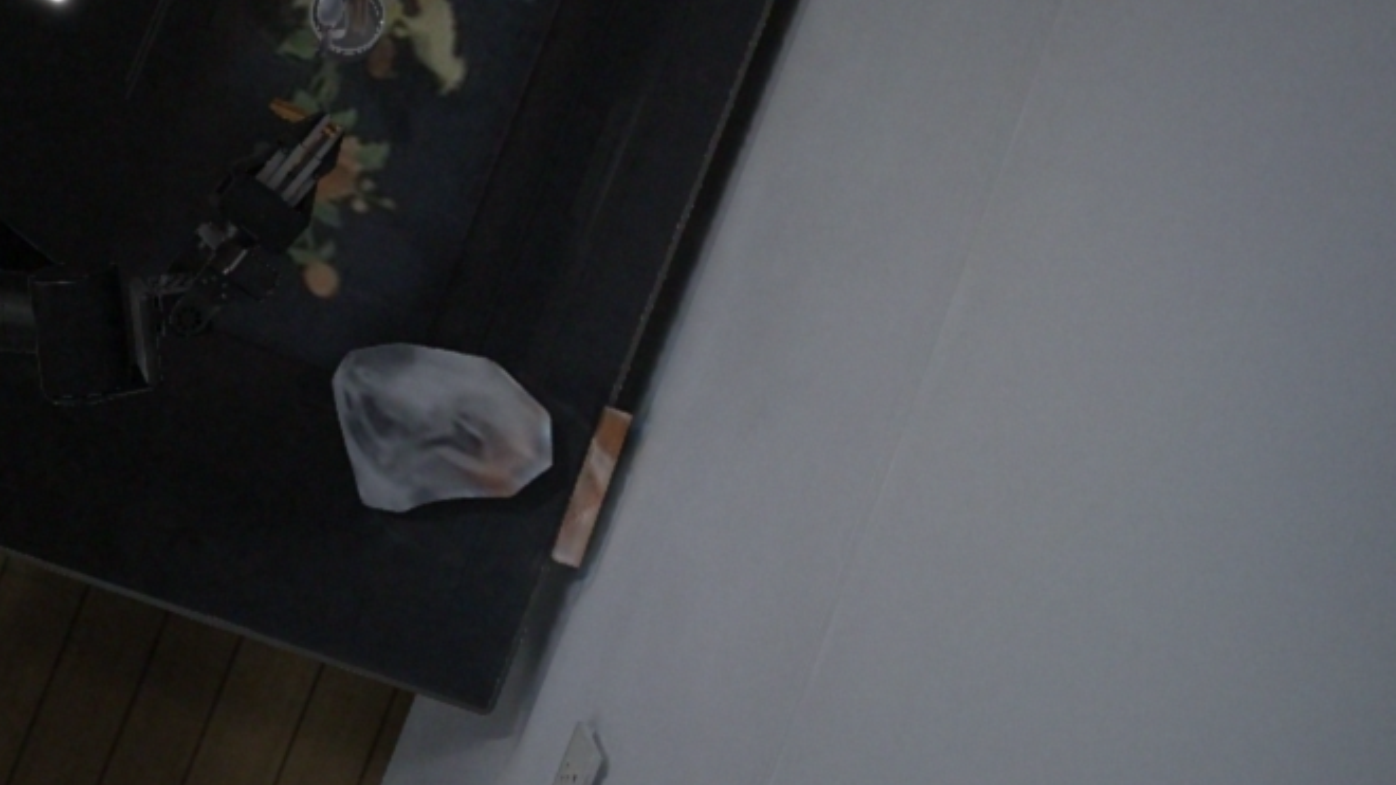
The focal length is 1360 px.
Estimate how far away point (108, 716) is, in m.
2.35
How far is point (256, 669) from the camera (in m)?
2.40
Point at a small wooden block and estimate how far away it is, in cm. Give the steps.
Pixel: (589, 504)
Edge pixels: (564, 562), (618, 410)
Size in pixels = sqrt((618 - 564)^2 + (562 - 410)^2) = 161 px
Real size ≈ 19.1 cm
Depth = focal length * real size / size in pixels = 1360 * 19.1 / 161 = 161.3 cm
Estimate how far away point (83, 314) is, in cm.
119.9
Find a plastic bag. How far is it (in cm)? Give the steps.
Pixel: (396, 426)
Edge pixels: (342, 435), (543, 407)
Size in pixels = sqrt((543 - 342)^2 + (435 - 407)^2) = 203 px
Real size ≈ 23.7 cm
Depth = focal length * real size / size in pixels = 1360 * 23.7 / 203 = 158.8 cm
